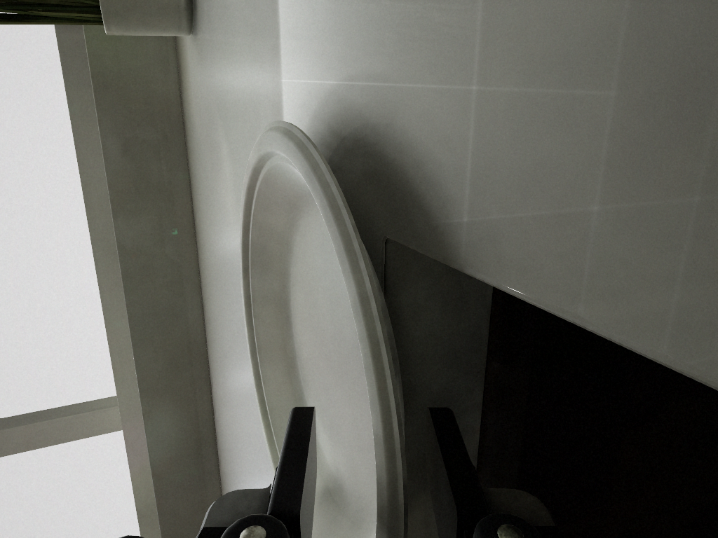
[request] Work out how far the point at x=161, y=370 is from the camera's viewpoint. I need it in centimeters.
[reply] Somewhere near 71.6cm.
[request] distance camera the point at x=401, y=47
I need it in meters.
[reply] Close to 0.101m.
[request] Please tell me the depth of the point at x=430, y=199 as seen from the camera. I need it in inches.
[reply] Looks like 3.8in.
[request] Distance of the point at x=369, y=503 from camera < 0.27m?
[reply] Yes.
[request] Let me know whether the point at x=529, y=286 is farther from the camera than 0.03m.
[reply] Yes.
